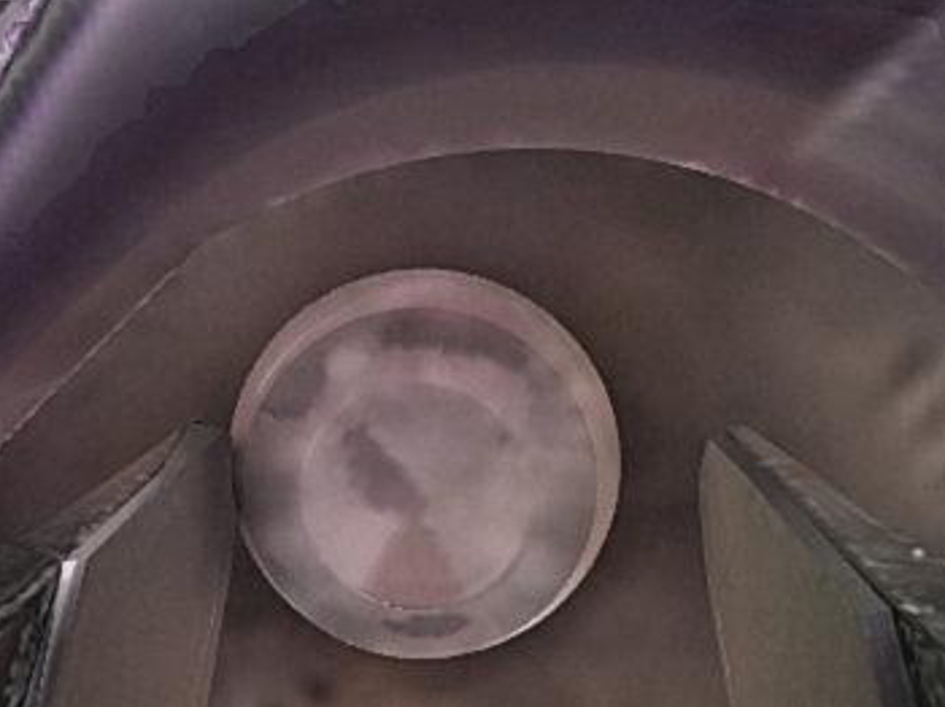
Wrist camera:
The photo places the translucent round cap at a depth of 0.132 meters.
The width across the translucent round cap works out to 0.047 meters.
